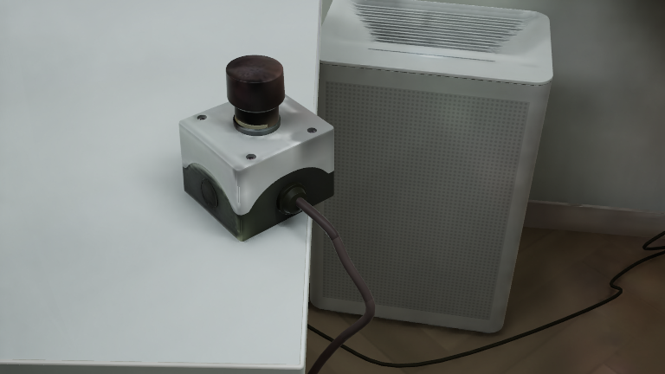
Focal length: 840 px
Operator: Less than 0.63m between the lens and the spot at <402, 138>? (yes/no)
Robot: No.
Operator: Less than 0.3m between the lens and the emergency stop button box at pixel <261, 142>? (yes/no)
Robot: No.
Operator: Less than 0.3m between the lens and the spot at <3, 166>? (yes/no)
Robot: No.
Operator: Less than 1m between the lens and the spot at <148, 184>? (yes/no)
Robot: Yes.
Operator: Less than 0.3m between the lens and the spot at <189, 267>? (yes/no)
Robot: No.
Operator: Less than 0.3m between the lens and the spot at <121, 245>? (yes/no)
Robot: No.
